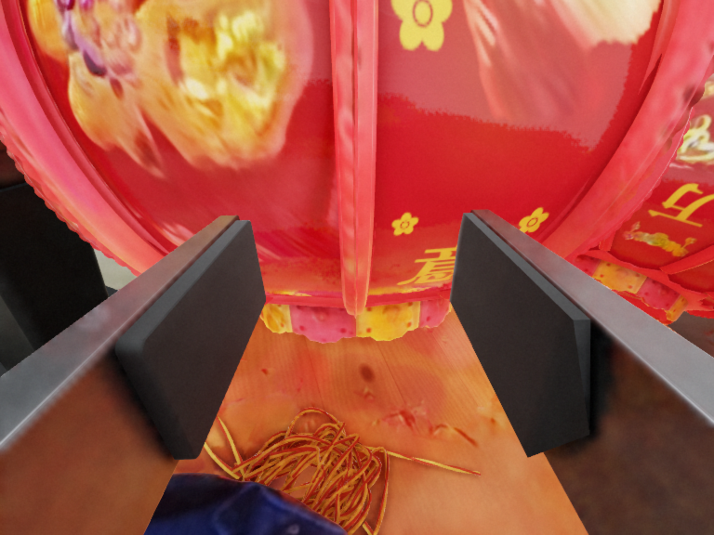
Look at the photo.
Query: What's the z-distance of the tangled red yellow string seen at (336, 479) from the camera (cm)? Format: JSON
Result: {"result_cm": 28.6}
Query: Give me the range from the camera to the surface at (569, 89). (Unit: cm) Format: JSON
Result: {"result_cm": 12.8}
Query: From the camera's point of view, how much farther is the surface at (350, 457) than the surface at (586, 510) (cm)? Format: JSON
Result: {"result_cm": 27.2}
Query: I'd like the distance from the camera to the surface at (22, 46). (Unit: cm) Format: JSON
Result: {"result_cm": 12.5}
